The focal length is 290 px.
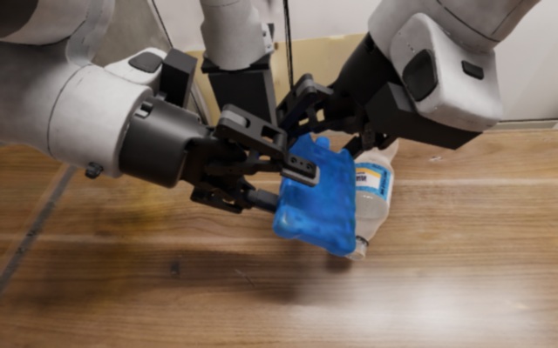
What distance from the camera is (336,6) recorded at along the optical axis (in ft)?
4.010

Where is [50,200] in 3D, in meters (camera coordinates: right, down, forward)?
(-0.417, 0.048, 0.526)

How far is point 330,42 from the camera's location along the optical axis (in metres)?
1.332

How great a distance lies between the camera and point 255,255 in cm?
41.9

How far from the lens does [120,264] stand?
1.420 feet

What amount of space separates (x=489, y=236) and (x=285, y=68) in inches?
47.96

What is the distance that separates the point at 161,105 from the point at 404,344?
0.364m

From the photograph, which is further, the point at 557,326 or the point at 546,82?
the point at 546,82

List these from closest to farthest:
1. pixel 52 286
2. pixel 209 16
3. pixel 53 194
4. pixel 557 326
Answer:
1. pixel 557 326
2. pixel 52 286
3. pixel 53 194
4. pixel 209 16

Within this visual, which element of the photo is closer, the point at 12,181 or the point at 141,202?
the point at 141,202

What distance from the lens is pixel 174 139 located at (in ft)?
0.775

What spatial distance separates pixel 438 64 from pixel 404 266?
0.289 meters

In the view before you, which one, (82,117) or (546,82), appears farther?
(546,82)

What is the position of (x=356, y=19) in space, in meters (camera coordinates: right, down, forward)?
(0.338, -0.677, 1.264)

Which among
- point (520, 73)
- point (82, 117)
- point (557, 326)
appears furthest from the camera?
point (520, 73)

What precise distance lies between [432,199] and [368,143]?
181 mm

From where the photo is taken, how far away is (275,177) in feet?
1.646

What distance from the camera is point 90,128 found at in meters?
0.215

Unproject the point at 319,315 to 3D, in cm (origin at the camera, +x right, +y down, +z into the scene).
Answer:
(5.1, 17.7, 36.1)

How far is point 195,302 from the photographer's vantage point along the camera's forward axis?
38.8 cm

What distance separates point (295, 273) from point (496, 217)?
0.980 feet

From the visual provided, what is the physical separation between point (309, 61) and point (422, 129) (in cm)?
129.0

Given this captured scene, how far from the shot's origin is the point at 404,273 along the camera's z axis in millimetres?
380
